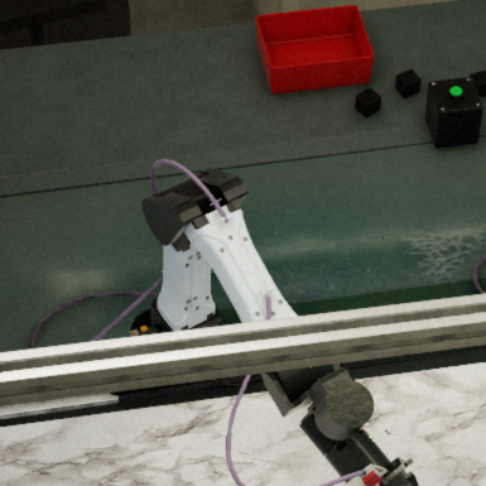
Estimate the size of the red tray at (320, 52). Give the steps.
Actual span ≈ 16.7 cm
Edge pixels: (260, 55), (369, 43)
Apparent span = sqrt((369 - 260)^2 + (55 - 43)^2) = 110 px
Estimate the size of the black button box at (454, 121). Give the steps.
Actual span ≈ 10.0 cm
Edge pixels: (449, 79), (458, 146)
Apparent span = sqrt((458 - 449)^2 + (146 - 79)^2) = 68 px
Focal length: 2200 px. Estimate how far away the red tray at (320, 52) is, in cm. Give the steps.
Depth = focal length * actual span / apparent span = 2200 * 16.7 / 110 = 334.0 cm
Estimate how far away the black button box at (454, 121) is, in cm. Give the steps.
Depth = focal length * actual span / apparent span = 2200 * 10.0 / 68 = 323.5 cm
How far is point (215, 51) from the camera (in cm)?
339.0
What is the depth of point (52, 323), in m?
3.025
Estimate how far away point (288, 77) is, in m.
3.315
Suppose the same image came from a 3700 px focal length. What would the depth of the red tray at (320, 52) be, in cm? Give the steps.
Depth = focal length * actual span / apparent span = 3700 * 16.7 / 110 = 561.7 cm
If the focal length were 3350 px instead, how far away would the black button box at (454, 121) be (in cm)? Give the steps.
Depth = focal length * actual span / apparent span = 3350 * 10.0 / 68 = 492.6 cm
